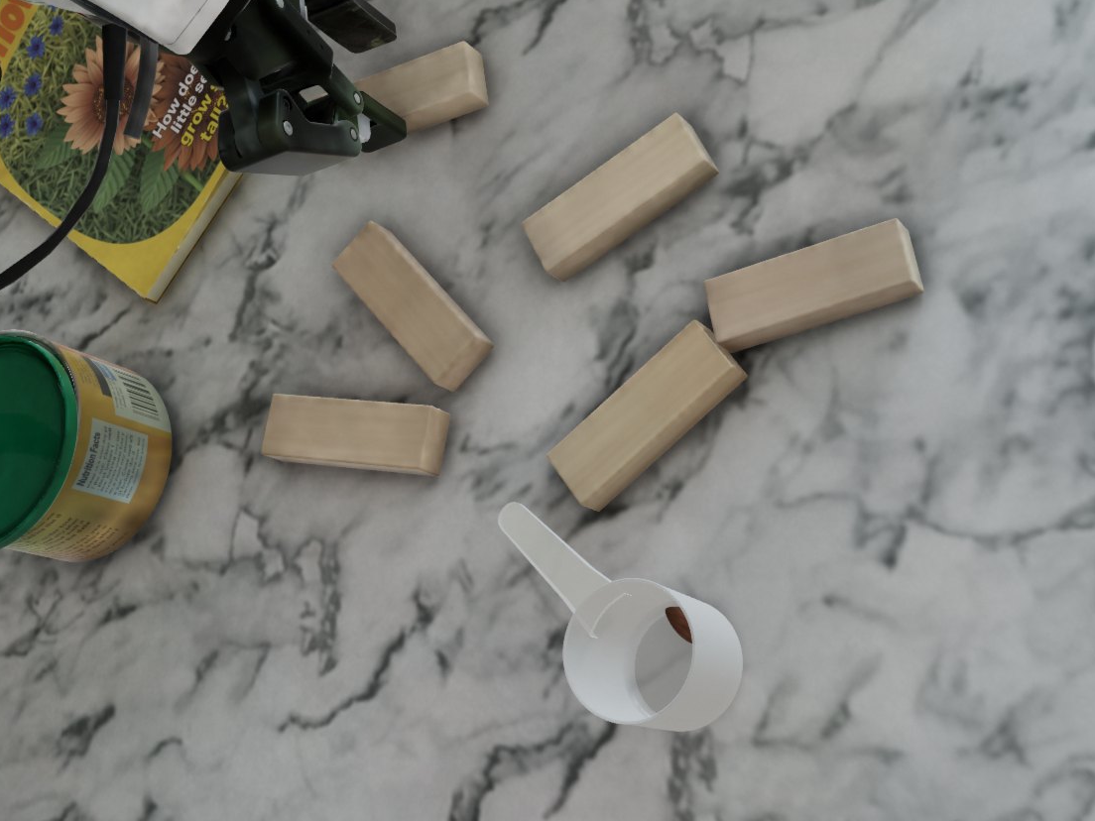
> Ignore everything else; how wide is the wooden block at (864,253)? (in millimeters) Number only.
28
> How far back from the lens is the wooden block at (864,253)? (in millimeters) Number only.
633
> The wooden block at (864,253) — how long is it? (in millimeters) Number only.
77
